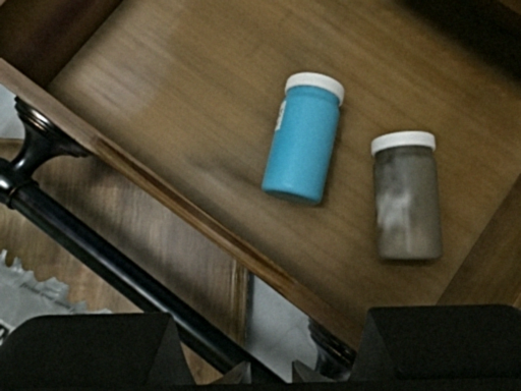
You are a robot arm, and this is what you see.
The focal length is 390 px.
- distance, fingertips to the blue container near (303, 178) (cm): 12.9
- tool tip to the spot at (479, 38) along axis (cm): 23.2
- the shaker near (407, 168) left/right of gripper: right
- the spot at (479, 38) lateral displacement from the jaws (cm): right: 17.3
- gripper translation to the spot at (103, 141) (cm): left: 9.0 / up: 6.0 / forward: 9.9
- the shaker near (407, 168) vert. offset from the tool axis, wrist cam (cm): up: 3.1
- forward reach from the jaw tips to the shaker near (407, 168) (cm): 12.9
